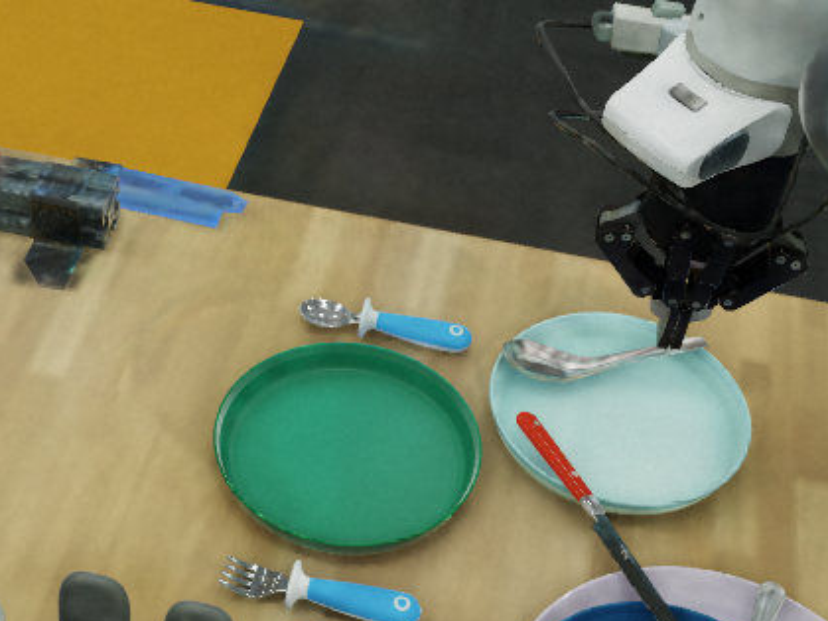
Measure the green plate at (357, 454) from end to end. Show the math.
Real span: about 18.6 cm
Opposite edges: (213, 447), (482, 447)
Span in the image = 482 - 213 = 269 px
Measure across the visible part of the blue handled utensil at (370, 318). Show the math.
Real span: about 13.1 cm
Opposite edges: (299, 306), (470, 336)
Span in the image = sqrt((470 - 299)^2 + (336 - 306)^2) = 174 px
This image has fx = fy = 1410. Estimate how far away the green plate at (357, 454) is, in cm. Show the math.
Depth = focal length * real span / span in the image = 1410 * 18.6 / 269 = 97.5 cm
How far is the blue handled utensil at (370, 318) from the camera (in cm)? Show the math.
Depth = focal length * real span / span in the image = 1410 * 13.1 / 174 = 106.2 cm
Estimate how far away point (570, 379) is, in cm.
102.1
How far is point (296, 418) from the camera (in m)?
0.999
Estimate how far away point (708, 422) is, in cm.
101.9
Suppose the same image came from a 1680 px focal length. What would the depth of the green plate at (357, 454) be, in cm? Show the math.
Depth = focal length * real span / span in the image = 1680 * 18.6 / 269 = 116.2 cm
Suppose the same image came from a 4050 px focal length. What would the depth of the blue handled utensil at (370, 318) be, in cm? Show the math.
Depth = focal length * real span / span in the image = 4050 * 13.1 / 174 = 304.9 cm
